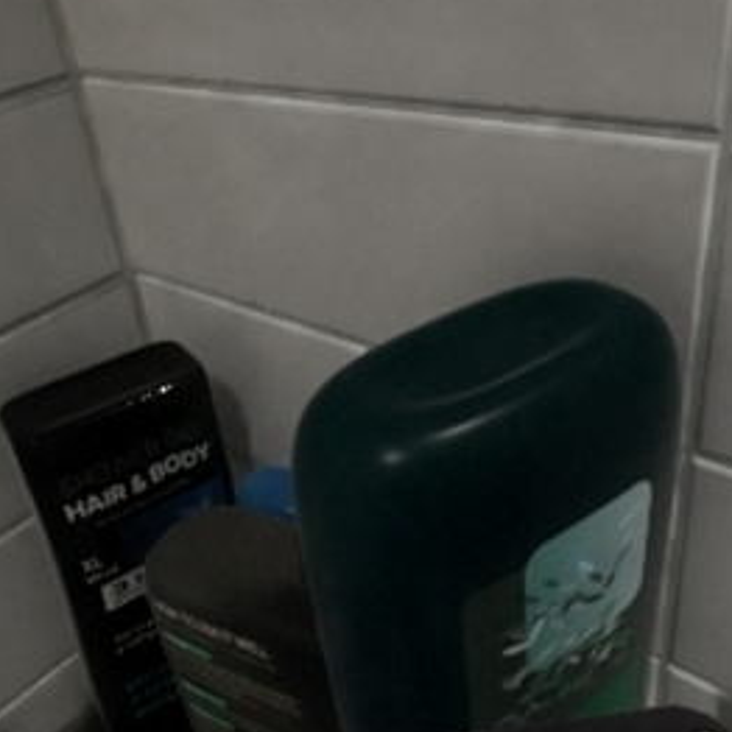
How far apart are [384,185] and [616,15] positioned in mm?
76

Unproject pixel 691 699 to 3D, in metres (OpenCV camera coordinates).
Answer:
(0.091, 0.094, 0.239)

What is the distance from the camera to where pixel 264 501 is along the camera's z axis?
285mm

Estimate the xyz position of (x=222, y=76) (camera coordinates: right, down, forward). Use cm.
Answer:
(-4.1, -8.3, 24.5)

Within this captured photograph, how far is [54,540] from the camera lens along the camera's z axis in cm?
27.9

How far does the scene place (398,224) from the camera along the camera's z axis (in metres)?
0.23

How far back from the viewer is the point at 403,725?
163 millimetres

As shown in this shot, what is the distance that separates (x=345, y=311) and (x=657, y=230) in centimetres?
10.4

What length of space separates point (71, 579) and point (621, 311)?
0.21 metres

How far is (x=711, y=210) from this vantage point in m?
0.17

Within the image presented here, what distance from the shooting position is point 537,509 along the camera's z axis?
14.6cm

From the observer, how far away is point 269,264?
0.891 feet

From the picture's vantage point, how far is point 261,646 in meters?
0.22

